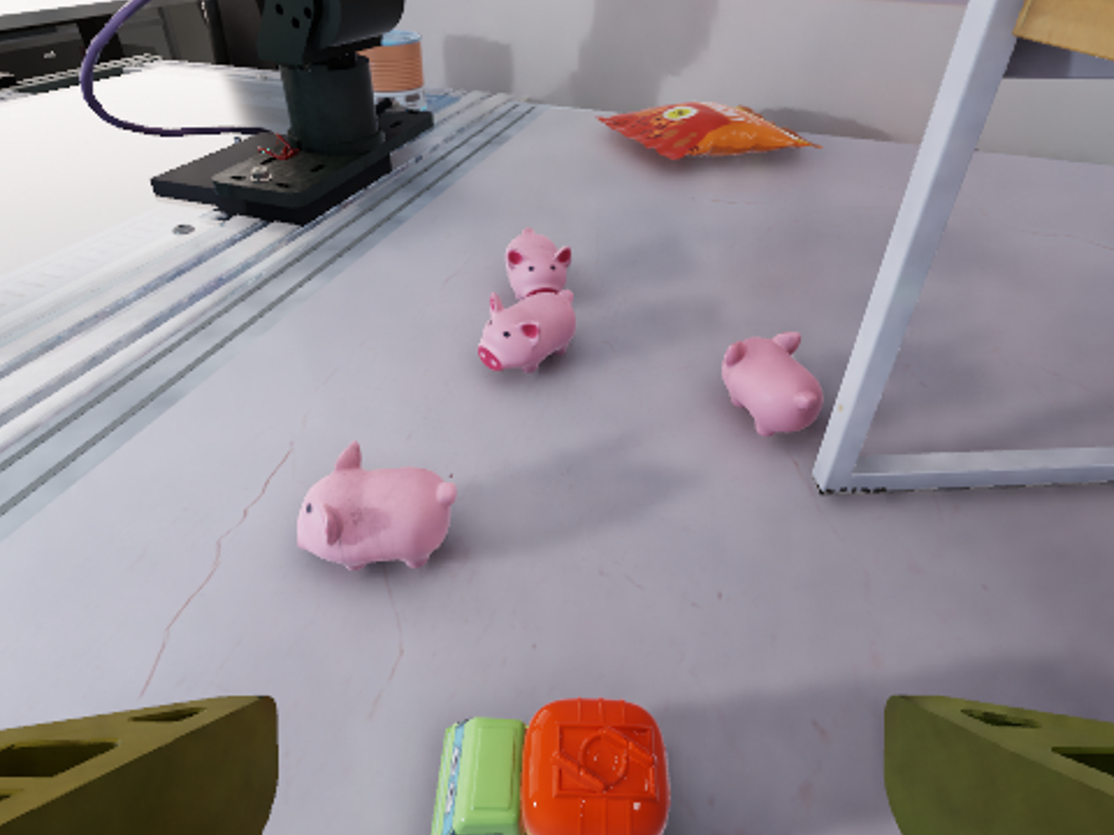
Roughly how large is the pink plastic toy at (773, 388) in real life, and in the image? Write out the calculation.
Actual size ≈ 4.2 cm
Opposite edges: (753, 336), (790, 431)
Apparent size = √((790 - 753)² + (431 - 336)²) = 102 px
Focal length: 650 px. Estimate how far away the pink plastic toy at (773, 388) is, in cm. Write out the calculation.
Depth = focal length × actual size / apparent size = 650 × 4.2 / 102 = 26.8 cm
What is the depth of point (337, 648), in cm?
18.5
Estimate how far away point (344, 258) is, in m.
0.39
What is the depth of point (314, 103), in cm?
44.9
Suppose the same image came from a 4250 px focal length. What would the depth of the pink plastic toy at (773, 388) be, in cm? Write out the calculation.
Depth = focal length × actual size / apparent size = 4250 × 4.2 / 102 = 175.0 cm
